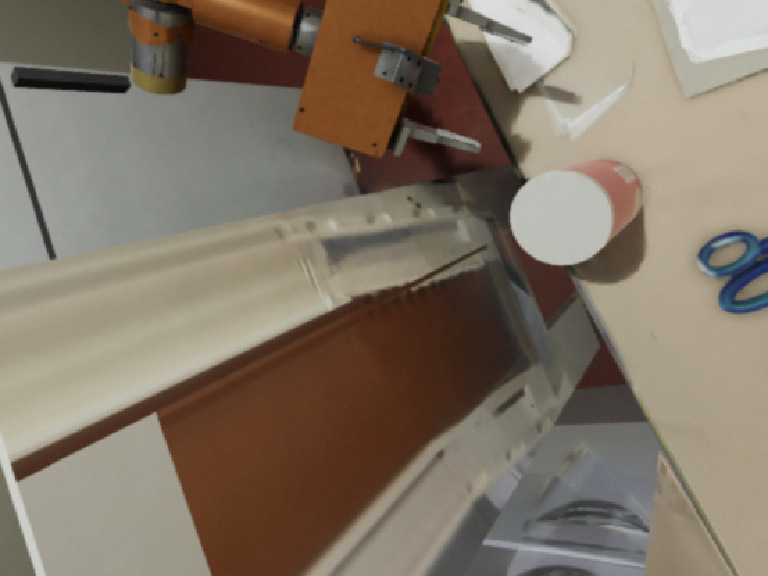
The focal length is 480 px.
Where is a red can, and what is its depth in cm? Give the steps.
Location: (565, 196)
Edges: (565, 166), (591, 256)
Size in the image = √((591 − 565)² + (256 − 166)²) = 94 px
Real size ≈ 7.8 cm
Depth = focal length × real size / size in the image = 480 × 7.8 / 94 = 39.8 cm
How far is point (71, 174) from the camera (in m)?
0.982
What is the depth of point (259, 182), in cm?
133.4
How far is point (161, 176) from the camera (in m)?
1.126
